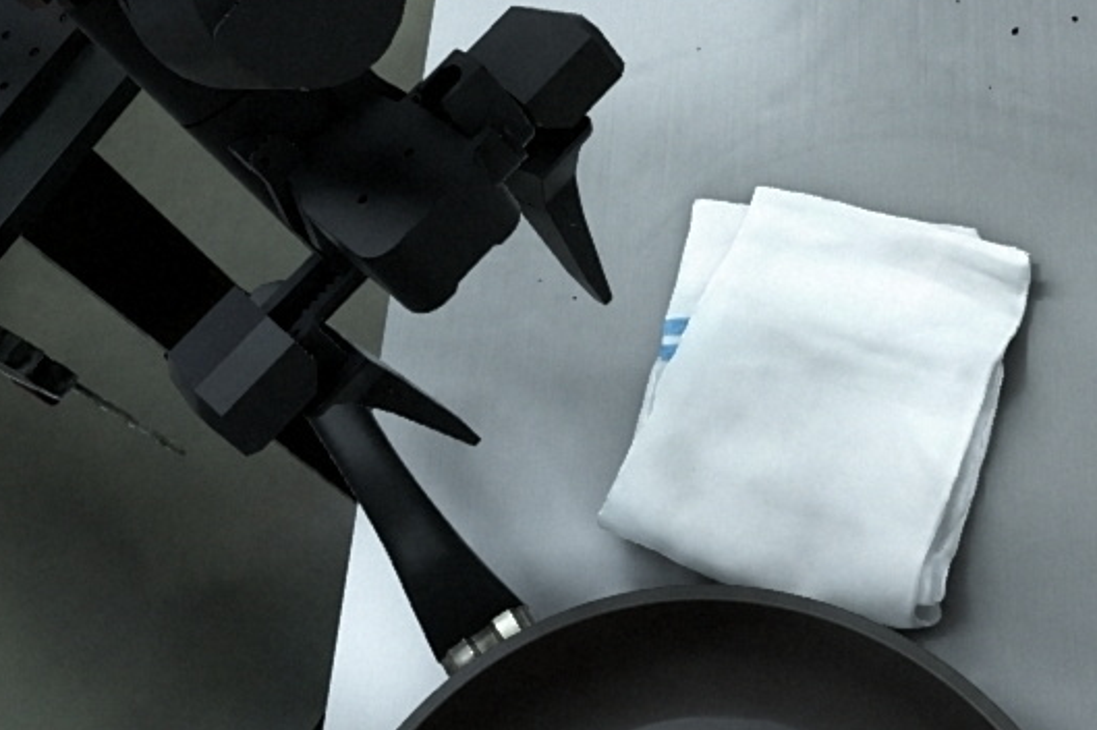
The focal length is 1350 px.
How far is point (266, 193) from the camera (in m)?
0.435
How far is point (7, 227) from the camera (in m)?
0.723
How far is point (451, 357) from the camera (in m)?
0.671
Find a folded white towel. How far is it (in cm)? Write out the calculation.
Position in the image: (797, 440)
Opposite edges: (659, 353), (986, 443)
Size in pixels = √((986 - 659)² + (443 - 353)²) = 339 px
Real size ≈ 15.7 cm
Distance = focal length × real size / size in pixels = 1350 × 15.7 / 339 = 62.5 cm
